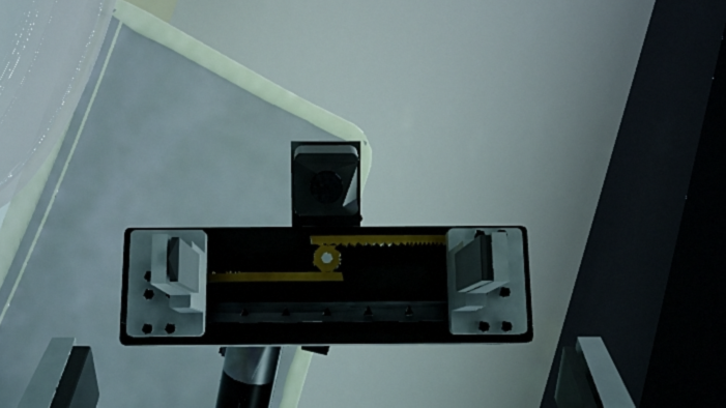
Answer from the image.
Operator: Sideways move to line up with the point at <312, 185>, please. I need it in cm. Count right as positive.
Robot: -0.6
Operator: How far is the point at <411, 342> from where the fingertips are, in cm?
Robot: 16.9
Operator: Does the point at <426, 329> appear on the left or right relative to the tool tip?
Robot: right
Operator: What's the distance from my viewpoint to the point at <426, 329>, in cm?
Robot: 31.8
